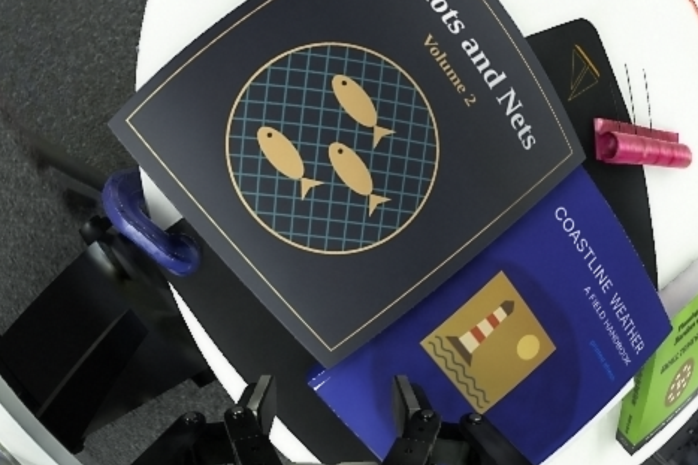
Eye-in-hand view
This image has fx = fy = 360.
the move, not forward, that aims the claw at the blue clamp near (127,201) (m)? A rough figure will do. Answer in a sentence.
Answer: To center the blue clamp on the tool axis, the gripper moves 0.15 metres left and 0.10 metres up.
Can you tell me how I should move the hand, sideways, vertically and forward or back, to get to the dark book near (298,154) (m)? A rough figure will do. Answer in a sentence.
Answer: The gripper-frame move from the fingertips to the dark book near (298,154) is 0.02 metres left, 0.12 metres up and 0.03 metres forward.
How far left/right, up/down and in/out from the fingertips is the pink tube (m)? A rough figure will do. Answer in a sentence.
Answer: My fingers reach the pink tube once I move 0.24 metres right, 0.17 metres up and 0.09 metres forward.
